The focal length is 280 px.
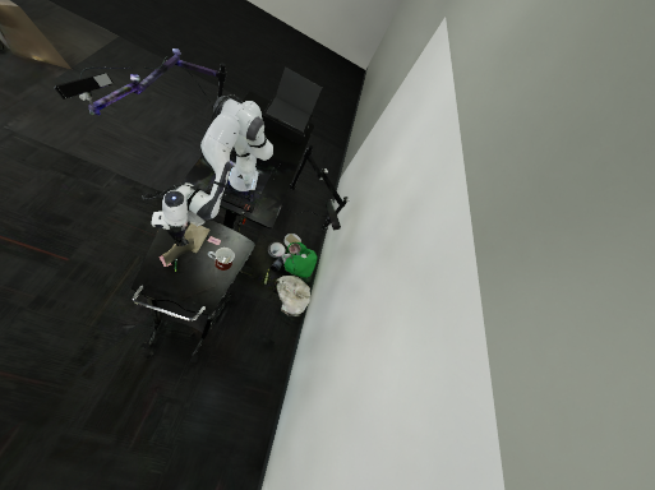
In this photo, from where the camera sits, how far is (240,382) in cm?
209.4

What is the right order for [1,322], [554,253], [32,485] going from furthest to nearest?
[1,322], [32,485], [554,253]

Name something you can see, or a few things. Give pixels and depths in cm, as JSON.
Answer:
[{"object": "green bag", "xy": [304, 260], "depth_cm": 265.6}]

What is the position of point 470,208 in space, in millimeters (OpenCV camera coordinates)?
(494, -123, 975)

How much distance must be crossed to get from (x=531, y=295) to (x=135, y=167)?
3148 millimetres

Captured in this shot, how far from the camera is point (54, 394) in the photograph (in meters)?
1.65

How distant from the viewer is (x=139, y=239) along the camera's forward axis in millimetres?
2306

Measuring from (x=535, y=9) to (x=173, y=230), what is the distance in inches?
65.27

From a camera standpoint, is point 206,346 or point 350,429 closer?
point 350,429

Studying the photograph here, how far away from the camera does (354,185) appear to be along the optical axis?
8.756ft

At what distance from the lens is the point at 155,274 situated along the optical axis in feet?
4.30

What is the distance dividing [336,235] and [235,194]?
3.512 feet

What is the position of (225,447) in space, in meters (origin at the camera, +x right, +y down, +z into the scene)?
(-0.714, 1.418, 1.862)

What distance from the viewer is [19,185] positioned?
2133mm

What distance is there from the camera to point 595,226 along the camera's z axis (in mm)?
590

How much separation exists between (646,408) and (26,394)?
8.789ft

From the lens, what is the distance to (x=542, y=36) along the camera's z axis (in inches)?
39.33
